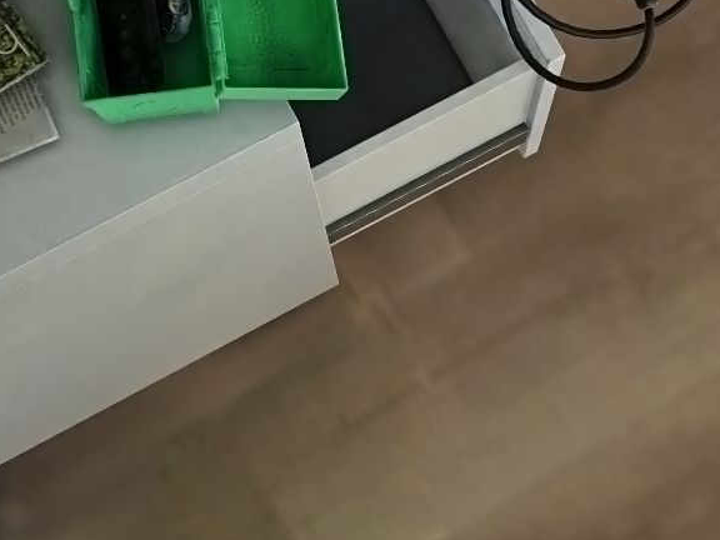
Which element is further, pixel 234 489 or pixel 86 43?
pixel 234 489

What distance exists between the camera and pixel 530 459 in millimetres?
1453

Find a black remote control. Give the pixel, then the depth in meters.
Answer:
[120,30], 0.894 meters

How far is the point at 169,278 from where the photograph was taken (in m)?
1.077

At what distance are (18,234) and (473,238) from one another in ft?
2.255

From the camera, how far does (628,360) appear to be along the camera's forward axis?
1.470 meters

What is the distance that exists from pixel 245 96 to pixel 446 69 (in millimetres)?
564

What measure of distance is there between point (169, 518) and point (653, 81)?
0.668m

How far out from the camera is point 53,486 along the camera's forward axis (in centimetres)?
146.4

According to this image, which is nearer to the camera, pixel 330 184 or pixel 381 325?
pixel 330 184

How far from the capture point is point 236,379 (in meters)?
1.479

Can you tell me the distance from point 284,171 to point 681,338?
0.635m

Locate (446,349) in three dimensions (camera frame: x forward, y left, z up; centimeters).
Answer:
(147.8, -8.8, -8.0)

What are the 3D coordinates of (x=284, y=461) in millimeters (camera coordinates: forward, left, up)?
(1461, 75, -191)

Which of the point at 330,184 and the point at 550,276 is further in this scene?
the point at 550,276

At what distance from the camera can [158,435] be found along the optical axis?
147.1cm

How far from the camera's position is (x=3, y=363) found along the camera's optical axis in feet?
3.486

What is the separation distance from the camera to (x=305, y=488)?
4.773 feet
